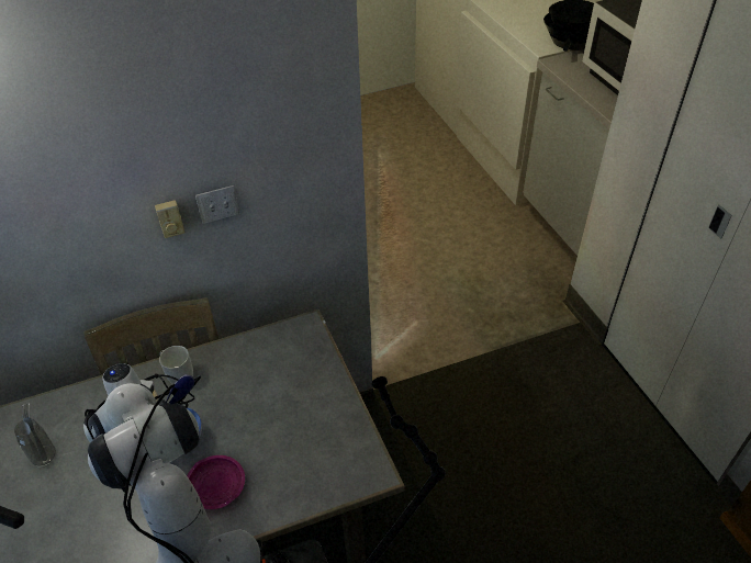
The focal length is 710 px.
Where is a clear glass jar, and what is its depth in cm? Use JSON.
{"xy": [40, 451], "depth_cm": 211.3}
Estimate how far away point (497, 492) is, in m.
2.820
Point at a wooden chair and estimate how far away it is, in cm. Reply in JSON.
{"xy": [152, 322], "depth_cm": 240.3}
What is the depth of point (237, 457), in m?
2.137
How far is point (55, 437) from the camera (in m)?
2.233
